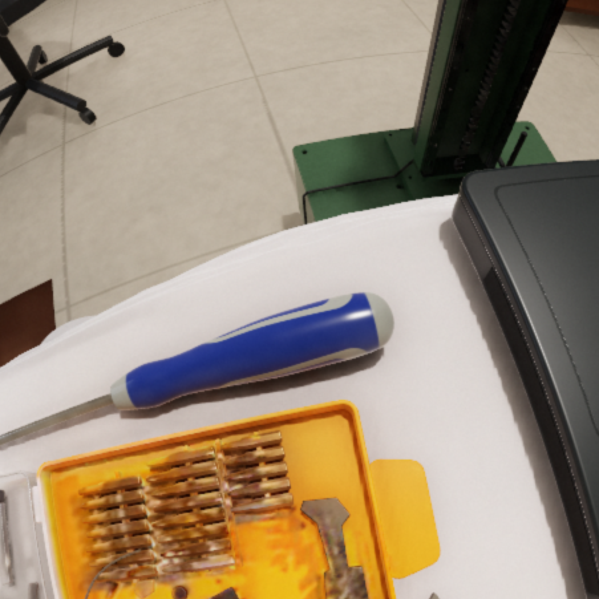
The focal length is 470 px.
Operator: If I'm looking through this camera, how far away is the surface at (359, 259)?
A) 60 millimeters
B) 33 millimeters
C) 107 millimeters
D) 191 millimeters
Robot: D) 191 millimeters
Operator: Next: the blue handled screwdriver at (290, 347) or the surface at (379, 152), which is closer to the camera?
A) the surface at (379, 152)
B) the blue handled screwdriver at (290, 347)
Robot: B) the blue handled screwdriver at (290, 347)
Operator: Pick the farther one: the surface at (280, 549) or the surface at (129, 270).
A) the surface at (280, 549)
B) the surface at (129, 270)
Robot: B) the surface at (129, 270)
Operator: Am I right that the surface at (409, 56) is closer to the camera than the surface at (404, 514), or not?
A) No
B) Yes
Robot: A) No
Operator: Could you estimate how far the orange screwdriver bit case at (80, 505) is from the camera?
A) 383 millimeters
B) 150 millimeters
C) 240 millimeters
Robot: B) 150 millimeters
Operator: At what distance from the camera does the surface at (553, 585) appear?
A) 34 millimeters
B) 131 millimeters
C) 53 millimeters
D) 84 millimeters
Robot: B) 131 millimeters
Operator: Kindly provide the distance between the surface at (379, 152) and the surface at (409, 56).
A) 742 millimeters
B) 1344 millimeters
Robot: A) 742 millimeters
